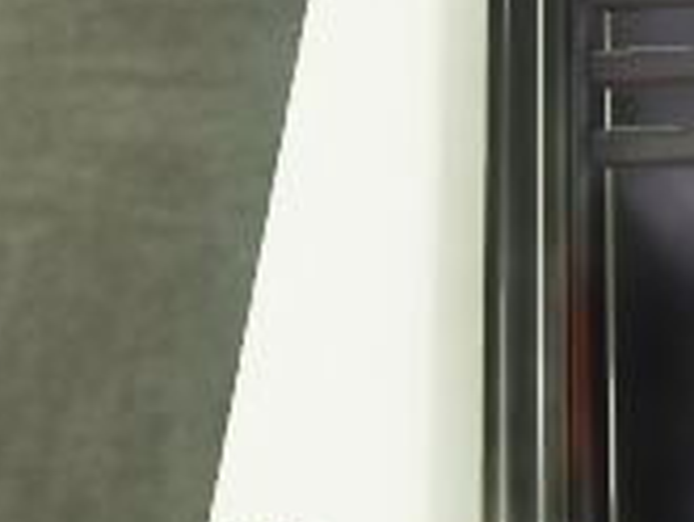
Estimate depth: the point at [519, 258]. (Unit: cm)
Roughly 52.3 cm.
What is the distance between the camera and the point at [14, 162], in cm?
Roughly 149.6 cm.
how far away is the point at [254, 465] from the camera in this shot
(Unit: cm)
Roughly 54.4 cm.
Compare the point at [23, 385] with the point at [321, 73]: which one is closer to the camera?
The point at [321, 73].
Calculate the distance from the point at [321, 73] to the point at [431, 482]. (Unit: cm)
Roughly 8.8 cm.
